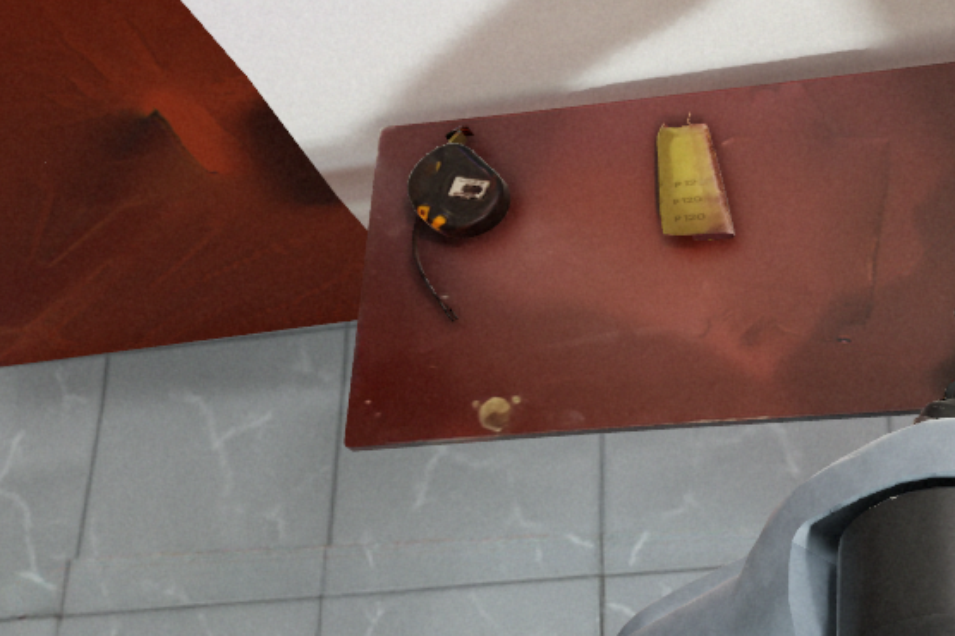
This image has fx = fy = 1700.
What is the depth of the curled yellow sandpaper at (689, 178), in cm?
144.9
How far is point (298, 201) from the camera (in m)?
1.896
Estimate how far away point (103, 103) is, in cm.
168.5
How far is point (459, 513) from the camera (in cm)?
206.6
